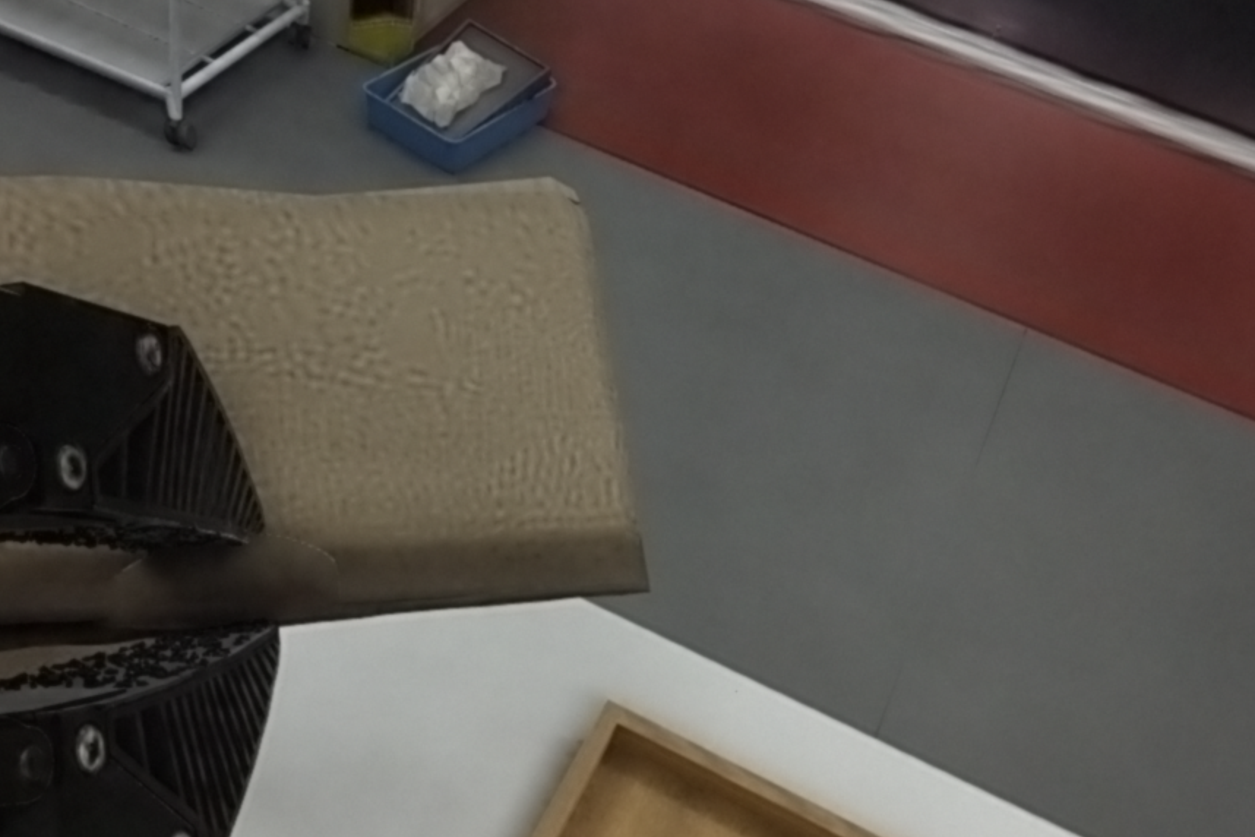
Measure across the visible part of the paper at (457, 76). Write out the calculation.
True span ≈ 15.1 cm
Edges: (416, 109), (482, 57)
Span in the image = √((482 - 416)² + (109 - 57)²) = 84 px
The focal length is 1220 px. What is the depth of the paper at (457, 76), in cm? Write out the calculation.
Distance = focal length · true span / span in the image = 1220 · 15.1 / 84 = 219.3 cm
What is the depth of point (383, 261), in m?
0.232
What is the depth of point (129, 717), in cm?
14.6
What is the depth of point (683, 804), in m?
0.501
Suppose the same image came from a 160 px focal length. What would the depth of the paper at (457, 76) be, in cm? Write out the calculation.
Distance = focal length · true span / span in the image = 160 · 15.1 / 84 = 28.8 cm
